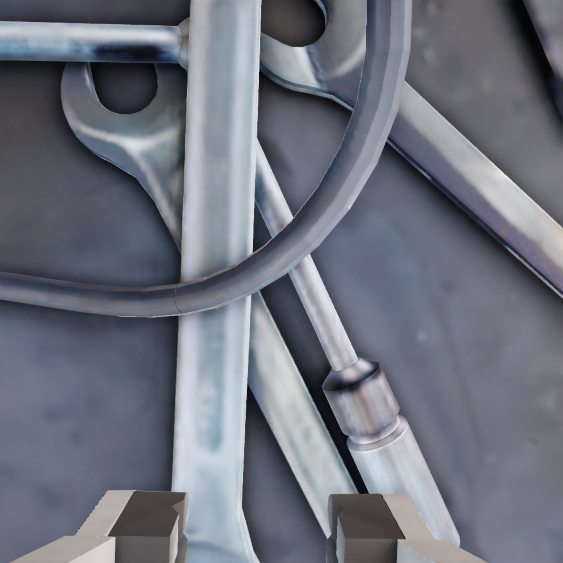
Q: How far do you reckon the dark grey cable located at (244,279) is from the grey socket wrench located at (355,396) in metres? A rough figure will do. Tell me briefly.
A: ~0.04 m
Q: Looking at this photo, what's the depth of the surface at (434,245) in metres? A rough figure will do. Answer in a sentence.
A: I'd say 0.12 m.
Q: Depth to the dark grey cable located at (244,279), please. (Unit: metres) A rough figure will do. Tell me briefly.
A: 0.08 m or so.
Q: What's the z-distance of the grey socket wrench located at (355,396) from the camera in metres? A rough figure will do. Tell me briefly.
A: Roughly 0.10 m.
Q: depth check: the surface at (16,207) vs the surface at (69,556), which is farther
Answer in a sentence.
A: The surface at (16,207) is more distant.
